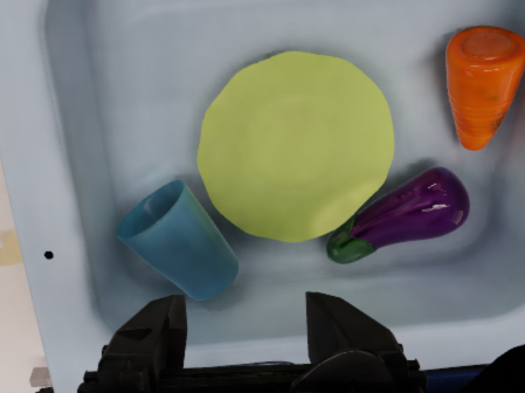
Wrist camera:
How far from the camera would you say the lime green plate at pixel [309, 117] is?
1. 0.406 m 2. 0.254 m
2
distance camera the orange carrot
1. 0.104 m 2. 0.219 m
2
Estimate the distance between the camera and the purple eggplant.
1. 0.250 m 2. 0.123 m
1
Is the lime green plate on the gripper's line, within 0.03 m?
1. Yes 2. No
2
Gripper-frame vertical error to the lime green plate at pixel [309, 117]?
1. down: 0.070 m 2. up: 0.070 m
2
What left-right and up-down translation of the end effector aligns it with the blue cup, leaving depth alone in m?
Left: 0.020 m, then up: 0.012 m.
